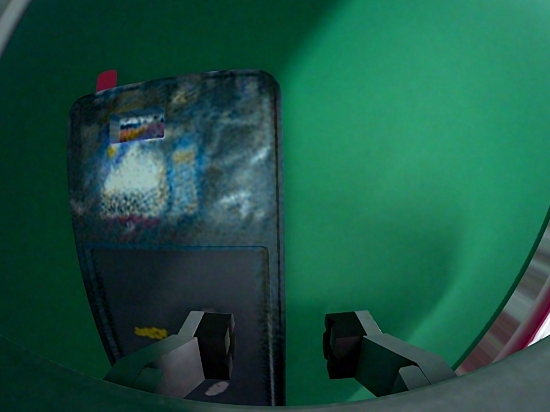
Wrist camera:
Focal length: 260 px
Operator: I'd like the distance from the camera to the surface at (208, 248). In meters, please. Answer in a sentence.
Robot: Relative to the camera, the surface at (208, 248) sits at a depth of 0.089 metres.
Operator: Depth estimate for the surface at (347, 410), please. In meters, please. Answer in a sentence.
Robot: Relative to the camera, the surface at (347, 410) sits at a depth of 0.033 metres.
Operator: From this vantage point, how far off is the surface at (264, 289) (meters)? Tell me briefly.
Robot: The scene depth at the surface at (264, 289) is 0.091 metres.
Operator: For the log: distance between the surface at (165, 283) and the surface at (208, 248) (meters)? Answer in a sentence.
Robot: The surface at (165, 283) and the surface at (208, 248) sit about 0.023 metres from each other.
Operator: What's the distance to the surface at (518, 371) from the camera position (meters)? Answer in a sentence.
Robot: The camera is separated from the surface at (518, 371) by 0.029 metres.
Operator: What is the depth value of the surface at (81, 206) (meters)? Tell me briefly.
Robot: The scene depth at the surface at (81, 206) is 0.084 metres.
